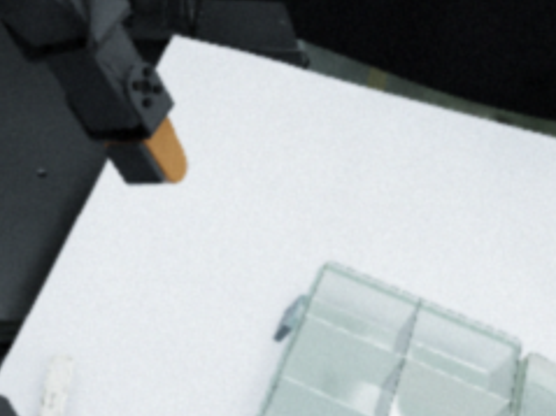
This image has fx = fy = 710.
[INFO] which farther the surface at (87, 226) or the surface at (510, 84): the surface at (510, 84)
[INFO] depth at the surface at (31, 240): 2.5ft
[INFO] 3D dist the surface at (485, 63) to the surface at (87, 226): 4.1ft
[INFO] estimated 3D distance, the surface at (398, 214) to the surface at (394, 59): 3.6ft
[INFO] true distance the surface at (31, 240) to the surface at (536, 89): 3.9ft
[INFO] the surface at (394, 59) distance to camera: 5.3ft
